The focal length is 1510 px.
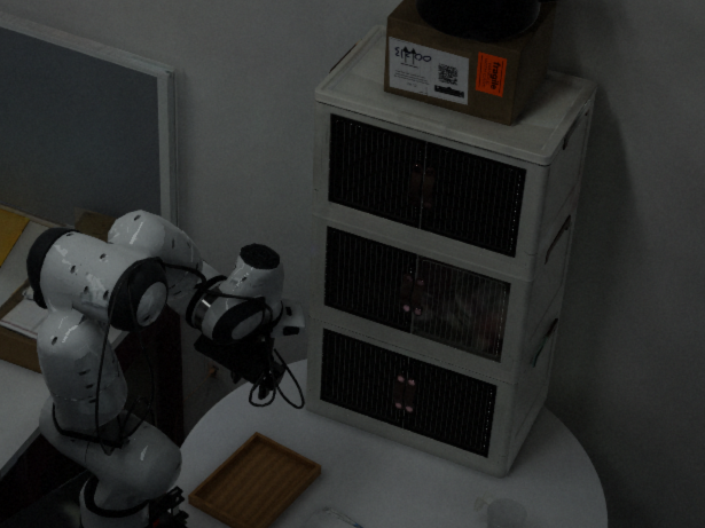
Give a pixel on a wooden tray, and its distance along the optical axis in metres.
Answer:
(282, 449), 3.207 metres

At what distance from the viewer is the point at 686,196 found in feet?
9.811

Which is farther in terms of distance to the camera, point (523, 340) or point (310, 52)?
point (310, 52)

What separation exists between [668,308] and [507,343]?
1.336 ft

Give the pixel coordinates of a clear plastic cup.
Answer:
(500, 521)

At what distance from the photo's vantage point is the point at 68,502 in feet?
9.183

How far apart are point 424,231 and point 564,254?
1.198ft

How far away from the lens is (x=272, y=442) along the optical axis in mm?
3217

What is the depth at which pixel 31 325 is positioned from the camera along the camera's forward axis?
3.369 m

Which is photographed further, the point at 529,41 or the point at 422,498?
the point at 422,498

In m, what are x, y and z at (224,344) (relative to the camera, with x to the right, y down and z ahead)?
(-0.215, 0.134, 2.537)

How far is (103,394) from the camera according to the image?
222.1 centimetres

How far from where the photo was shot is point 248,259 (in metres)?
2.530

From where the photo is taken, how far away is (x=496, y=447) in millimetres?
3147

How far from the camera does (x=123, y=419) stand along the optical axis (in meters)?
2.355

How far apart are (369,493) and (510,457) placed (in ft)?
1.015

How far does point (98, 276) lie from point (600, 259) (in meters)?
1.361

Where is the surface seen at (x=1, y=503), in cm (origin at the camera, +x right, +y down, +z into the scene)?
(-94.2, 64.3, 407.6)

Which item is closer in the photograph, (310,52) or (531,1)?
(531,1)
